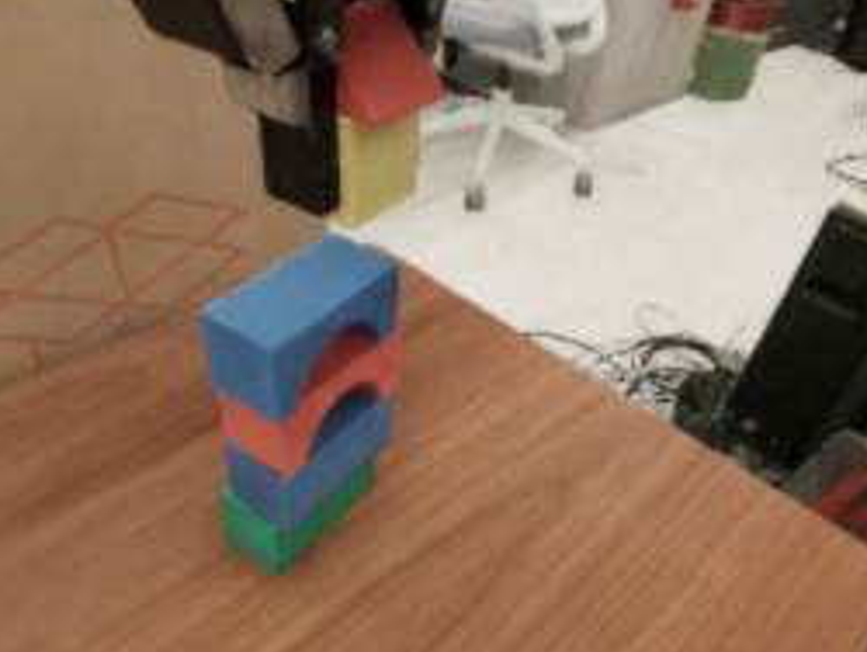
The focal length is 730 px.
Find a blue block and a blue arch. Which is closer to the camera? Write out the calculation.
Blue block: pixel (320, 476), depth ≈ 25.8 cm
Blue arch: pixel (313, 289), depth ≈ 22.0 cm
Comparison: 22.0 < 25.8
Answer: blue arch
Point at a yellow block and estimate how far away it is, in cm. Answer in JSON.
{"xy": [369, 157], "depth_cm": 18.2}
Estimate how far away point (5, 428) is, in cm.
32.4
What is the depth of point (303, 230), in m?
0.454
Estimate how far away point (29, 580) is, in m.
0.268
